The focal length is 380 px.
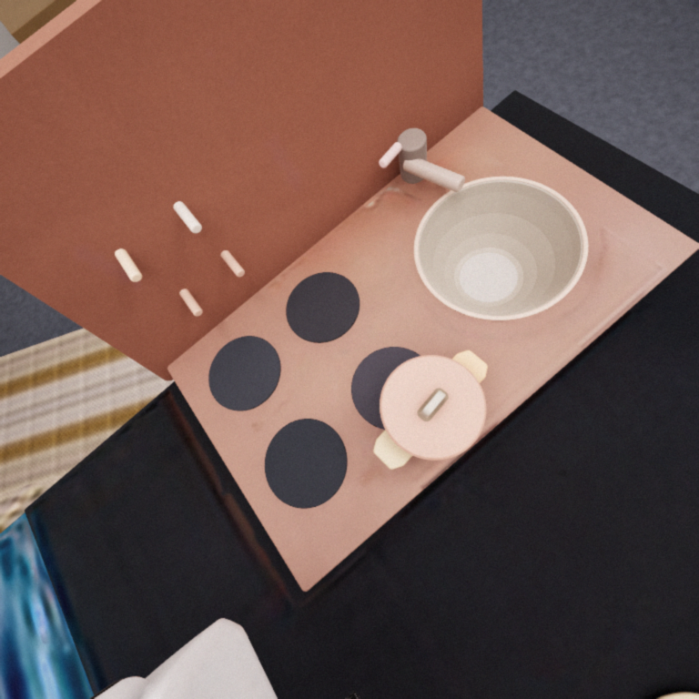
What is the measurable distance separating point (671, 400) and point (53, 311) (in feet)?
6.73

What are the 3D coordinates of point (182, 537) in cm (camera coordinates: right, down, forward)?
(-21.3, 23.9, 49.0)

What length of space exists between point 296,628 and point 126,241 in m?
0.45

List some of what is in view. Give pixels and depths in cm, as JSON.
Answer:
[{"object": "pink pot lid", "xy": [440, 426], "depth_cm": 35.5}]

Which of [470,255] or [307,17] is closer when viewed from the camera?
[307,17]

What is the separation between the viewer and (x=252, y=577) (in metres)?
0.46

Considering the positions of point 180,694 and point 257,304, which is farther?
point 257,304

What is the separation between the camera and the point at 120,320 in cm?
42.4

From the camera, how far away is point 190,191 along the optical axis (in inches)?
14.41

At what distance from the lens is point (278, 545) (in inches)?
16.82

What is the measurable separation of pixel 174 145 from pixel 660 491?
1.888 ft

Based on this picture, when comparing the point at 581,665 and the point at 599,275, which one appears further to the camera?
the point at 599,275

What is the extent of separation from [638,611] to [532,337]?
0.937ft

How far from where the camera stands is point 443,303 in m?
0.47

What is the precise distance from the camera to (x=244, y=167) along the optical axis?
383 millimetres

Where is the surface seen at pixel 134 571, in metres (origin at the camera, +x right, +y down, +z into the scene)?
(-0.274, 0.282, 0.490)

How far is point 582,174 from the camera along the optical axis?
487 mm

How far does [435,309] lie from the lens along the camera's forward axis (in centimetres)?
47.3
